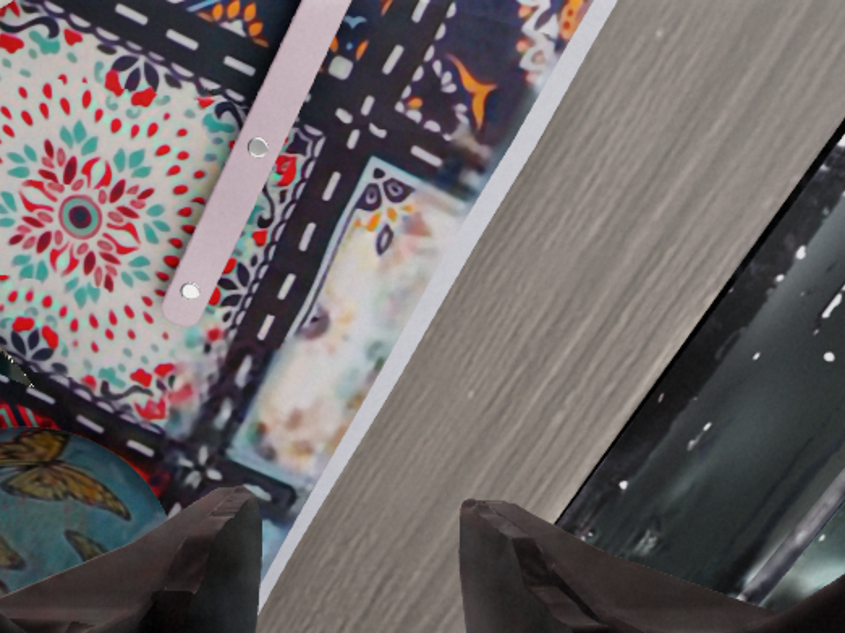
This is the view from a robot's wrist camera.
How far laterally do the gripper fingers have to travel to be aligned with the point at (x=431, y=556)?
Right by 27 mm.
Project the fingertip-to-point at (x=431, y=556) vector onto the approach axis: how long is it?
122 mm.
gripper has to go left to reach the point at (x=784, y=263)? Yes or no?
No.
If the gripper were to line up with the point at (x=768, y=446), would it shift left or right?
Right.
In gripper-forward terms, how far away is the point at (x=768, y=446) from the tips?
134 mm.
